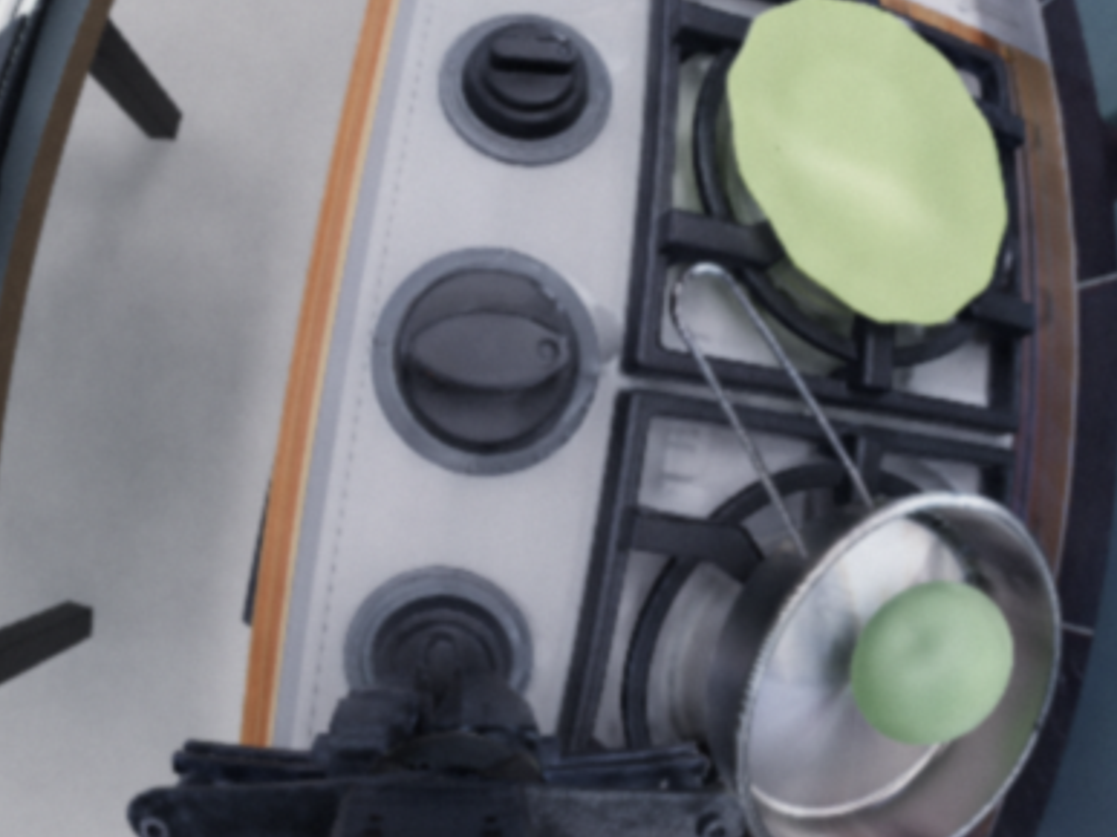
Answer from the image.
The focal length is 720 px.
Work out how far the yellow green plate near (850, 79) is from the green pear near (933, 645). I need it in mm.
Looks like 151 mm.

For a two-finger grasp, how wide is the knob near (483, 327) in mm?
Close to 46 mm.

